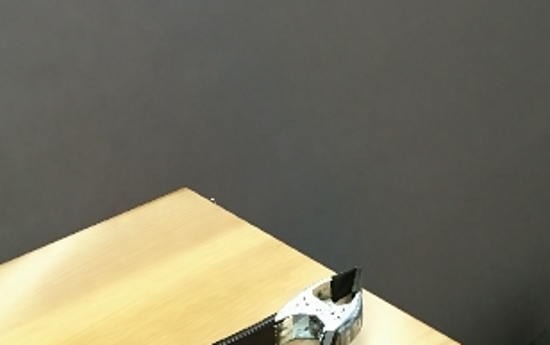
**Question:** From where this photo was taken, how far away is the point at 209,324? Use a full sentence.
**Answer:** The distance between the lens and the point at 209,324 is 59.9 cm.

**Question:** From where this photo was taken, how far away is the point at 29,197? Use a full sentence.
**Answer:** The distance between the lens and the point at 29,197 is 93.7 cm.

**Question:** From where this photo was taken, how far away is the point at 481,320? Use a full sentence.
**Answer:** The distance between the lens and the point at 481,320 is 167.0 cm.

